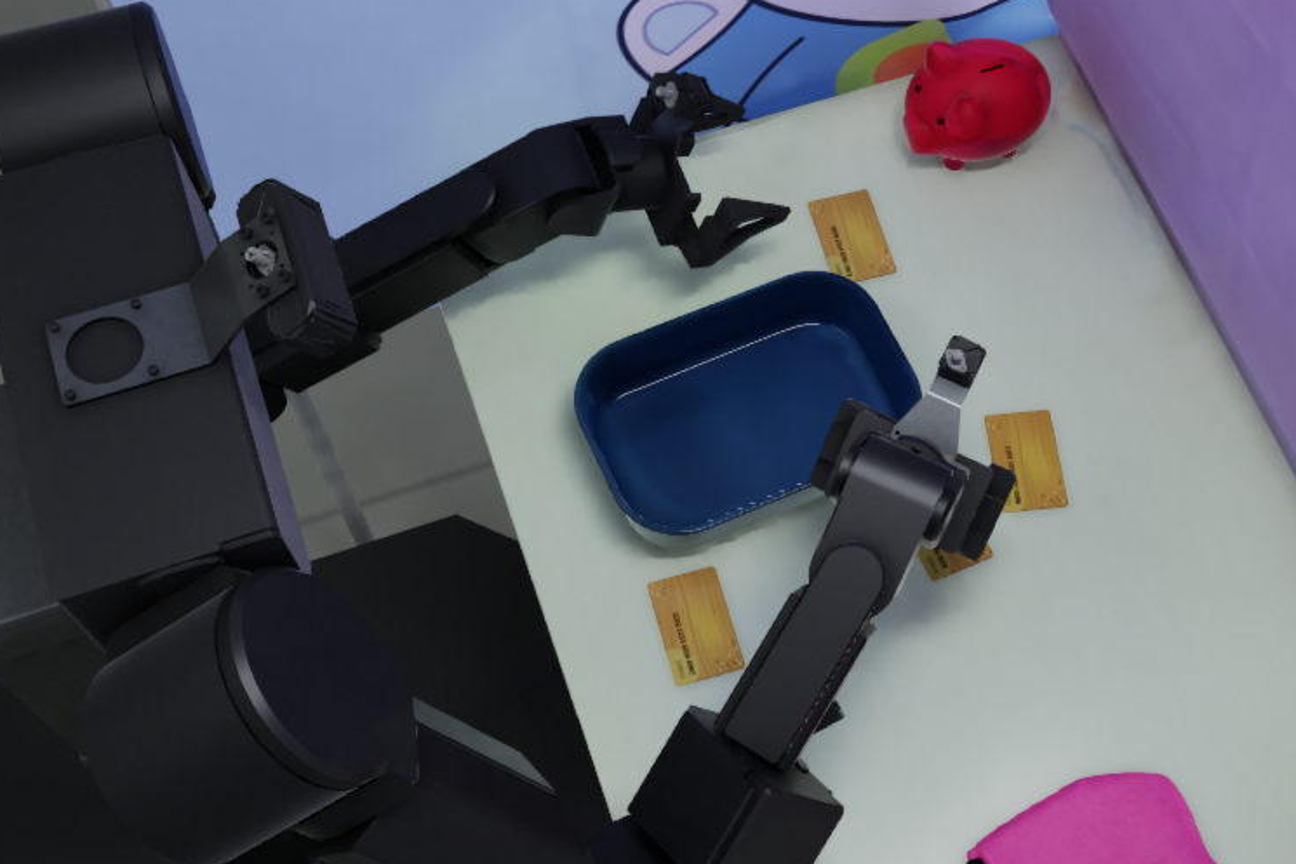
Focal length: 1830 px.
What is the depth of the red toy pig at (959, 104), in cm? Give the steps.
Actual size ≈ 12.4 cm
Edges: (904, 104), (1050, 104)
Size in pixels = 1050 - 904 = 146 px
Distance = focal length × actual size / size in pixels = 1830 × 12.4 / 146 = 155.4 cm
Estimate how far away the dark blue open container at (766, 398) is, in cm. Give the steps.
Actual size ≈ 25.6 cm
Edges: (600, 467), (899, 343)
Size in pixels = √((899 - 600)² + (467 - 343)²) = 324 px
Distance = focal length × actual size / size in pixels = 1830 × 25.6 / 324 = 144.6 cm
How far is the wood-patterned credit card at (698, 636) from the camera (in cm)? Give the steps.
Actual size ≈ 8.6 cm
Edges: (681, 573), (710, 677)
Size in pixels = √((710 - 681)² + (677 - 573)²) = 108 px
Distance = focal length × actual size / size in pixels = 1830 × 8.6 / 108 = 145.7 cm
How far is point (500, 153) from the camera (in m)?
1.37
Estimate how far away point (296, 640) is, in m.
0.91
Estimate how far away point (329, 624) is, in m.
0.94
